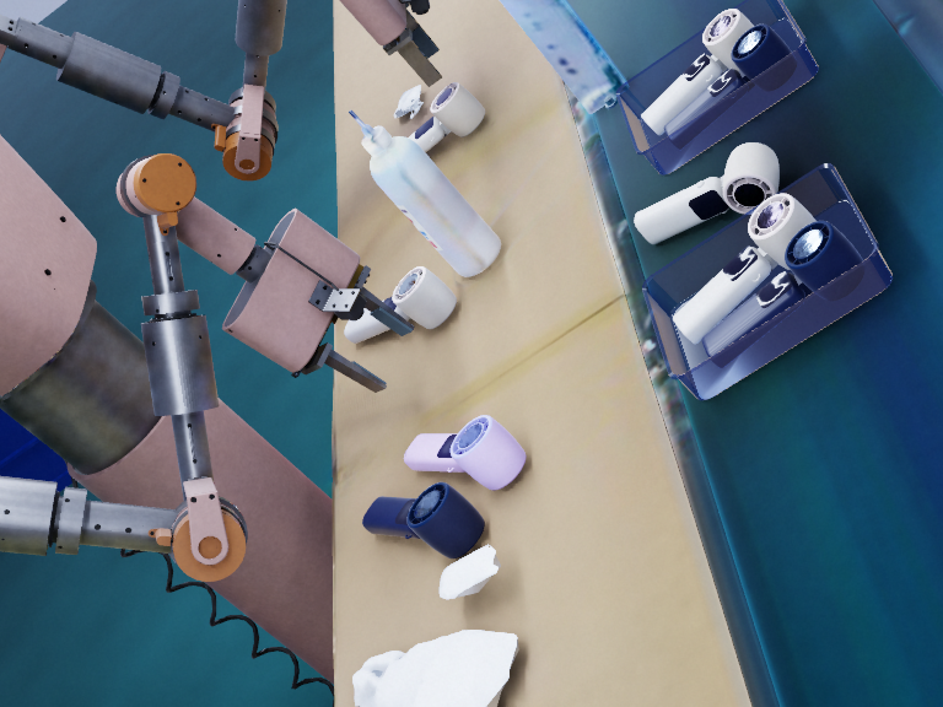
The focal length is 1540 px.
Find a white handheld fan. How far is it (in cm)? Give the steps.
Location: (425, 291)
Endpoints: (400, 280), (445, 320)
Size in the image = sqrt((445 - 400)^2 + (320 - 280)^2) = 60 px
Real size: about 7.3 cm
Distance = focal length * real size / size in the image = 1540 * 7.3 / 60 = 187.4 cm
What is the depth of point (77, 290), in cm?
163.5
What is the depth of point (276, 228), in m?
1.561
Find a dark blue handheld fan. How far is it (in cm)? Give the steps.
Location: (389, 516)
Endpoints: (418, 538), (436, 483)
Size in the image = sqrt((436 - 418)^2 + (538 - 483)^2) = 58 px
Real size: about 5.5 cm
Distance = focal length * real size / size in the image = 1540 * 5.5 / 58 = 146.0 cm
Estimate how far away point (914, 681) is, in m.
1.064
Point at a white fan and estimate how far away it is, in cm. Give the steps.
Location: (689, 208)
Endpoints: (648, 241), (777, 156)
Size in the image = sqrt((777 - 648)^2 + (241 - 156)^2) = 154 px
Real size: about 16.5 cm
Distance = focal length * real size / size in the image = 1540 * 16.5 / 154 = 165.0 cm
